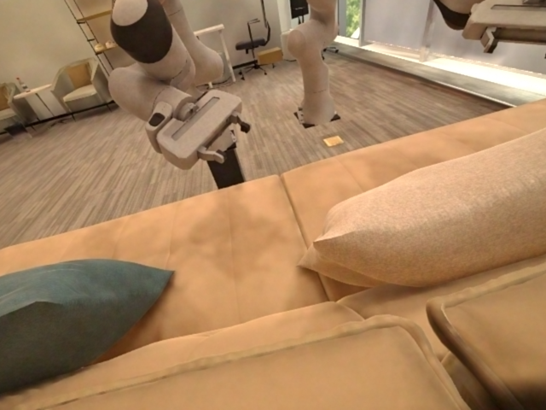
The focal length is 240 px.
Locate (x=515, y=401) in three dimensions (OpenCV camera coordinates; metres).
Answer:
(0.109, 0.088, 0.113)

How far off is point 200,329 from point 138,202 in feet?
4.793

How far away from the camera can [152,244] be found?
0.755 meters

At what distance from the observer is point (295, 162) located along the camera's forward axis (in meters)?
1.709

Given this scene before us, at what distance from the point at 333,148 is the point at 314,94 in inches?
30.06

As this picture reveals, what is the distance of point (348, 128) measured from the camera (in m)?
1.936

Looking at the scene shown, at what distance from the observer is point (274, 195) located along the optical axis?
853mm

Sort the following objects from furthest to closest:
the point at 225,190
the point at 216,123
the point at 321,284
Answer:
the point at 225,190
the point at 321,284
the point at 216,123

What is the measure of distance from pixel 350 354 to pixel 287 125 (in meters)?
2.211

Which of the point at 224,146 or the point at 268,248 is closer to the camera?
the point at 268,248

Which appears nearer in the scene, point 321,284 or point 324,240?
point 324,240

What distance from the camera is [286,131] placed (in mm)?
2108

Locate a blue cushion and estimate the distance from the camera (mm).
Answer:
(85, 316), 322 mm

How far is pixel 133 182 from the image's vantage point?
76.90 inches

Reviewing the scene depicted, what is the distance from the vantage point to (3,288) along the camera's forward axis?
0.317 m

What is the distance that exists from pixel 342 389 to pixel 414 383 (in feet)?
0.111

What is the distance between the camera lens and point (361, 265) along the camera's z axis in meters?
0.258

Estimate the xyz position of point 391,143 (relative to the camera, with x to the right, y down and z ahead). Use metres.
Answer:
(0.448, -0.237, 0.935)
